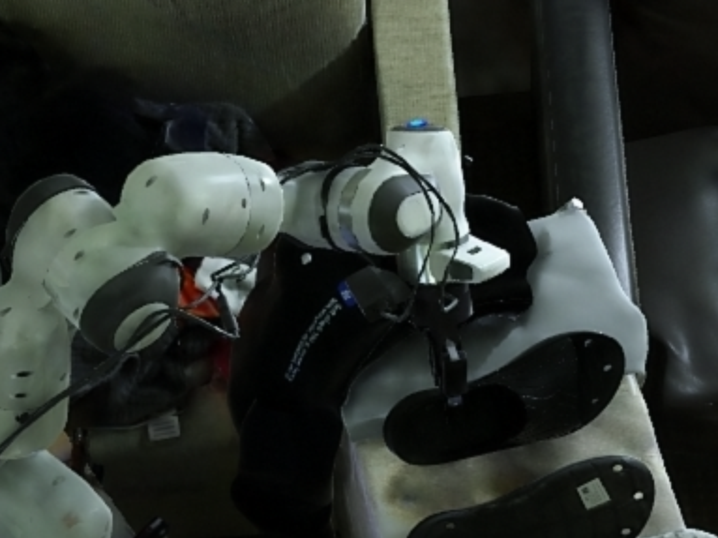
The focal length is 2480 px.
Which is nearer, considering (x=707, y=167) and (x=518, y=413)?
(x=518, y=413)

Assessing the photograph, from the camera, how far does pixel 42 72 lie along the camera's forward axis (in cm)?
377.6

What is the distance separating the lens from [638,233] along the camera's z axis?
386.2 centimetres

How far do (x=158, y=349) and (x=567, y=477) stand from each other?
3.154ft

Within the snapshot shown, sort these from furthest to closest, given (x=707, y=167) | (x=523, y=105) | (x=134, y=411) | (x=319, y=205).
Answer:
(x=523, y=105), (x=707, y=167), (x=134, y=411), (x=319, y=205)

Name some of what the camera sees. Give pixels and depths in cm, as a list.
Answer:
- black slipper [568, 383]: 290.1 cm

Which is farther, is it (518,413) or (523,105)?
(523,105)

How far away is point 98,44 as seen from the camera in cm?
375.3

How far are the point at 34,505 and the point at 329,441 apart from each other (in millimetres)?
550

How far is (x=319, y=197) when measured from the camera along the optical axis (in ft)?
9.168

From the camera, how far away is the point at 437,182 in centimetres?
280.3

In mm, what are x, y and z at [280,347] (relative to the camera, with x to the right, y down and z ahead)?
(-99, 99, 3116)

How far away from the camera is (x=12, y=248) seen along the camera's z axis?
2.551 metres

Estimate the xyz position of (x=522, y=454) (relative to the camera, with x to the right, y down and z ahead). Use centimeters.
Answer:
(19.6, 22.3, 297.5)

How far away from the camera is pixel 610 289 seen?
10.055ft

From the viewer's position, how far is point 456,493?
295.2 cm

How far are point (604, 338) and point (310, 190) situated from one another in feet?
1.336

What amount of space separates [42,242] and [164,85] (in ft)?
4.269
